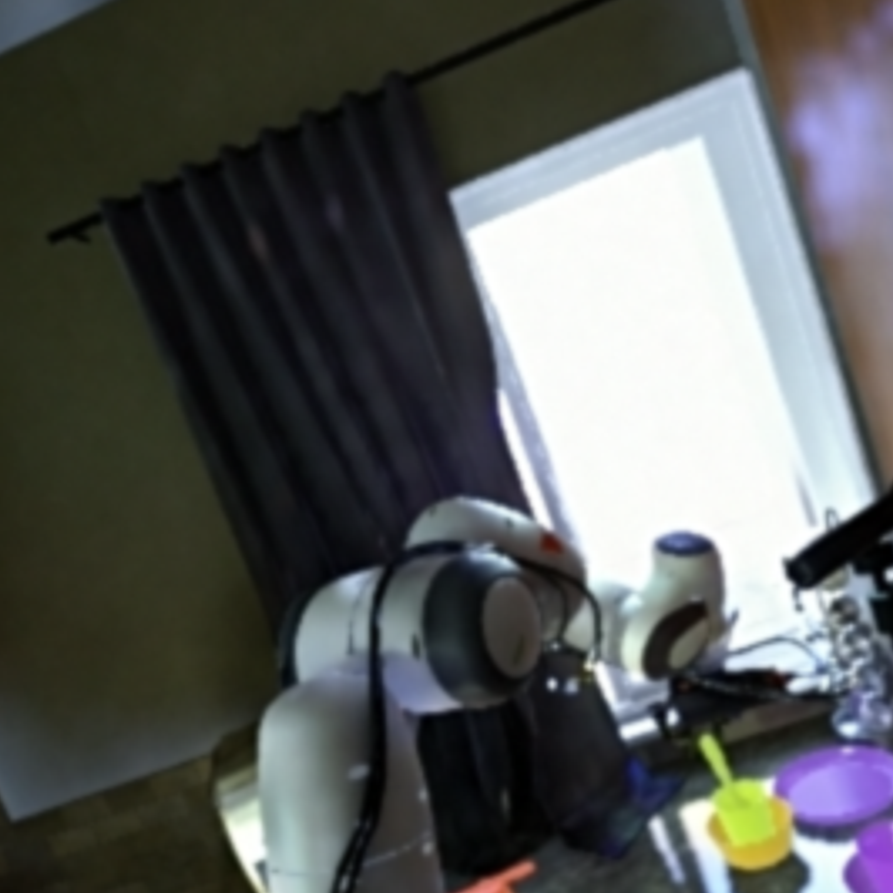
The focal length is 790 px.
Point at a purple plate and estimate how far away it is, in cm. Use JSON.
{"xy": [871, 773], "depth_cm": 116.8}
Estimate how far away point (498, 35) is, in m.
1.190
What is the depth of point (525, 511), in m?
1.297
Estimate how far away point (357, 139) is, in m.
1.215
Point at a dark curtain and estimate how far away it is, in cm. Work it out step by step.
Location: (374, 300)
Endpoints: (184, 421), (483, 301)
Size in pixels = √((483 - 184)² + (421 - 301)²) = 322 px
Physical size ≈ 53.5 cm
Depth = focal length · physical size / size in pixels = 790 · 53.5 / 322 = 131.3 cm
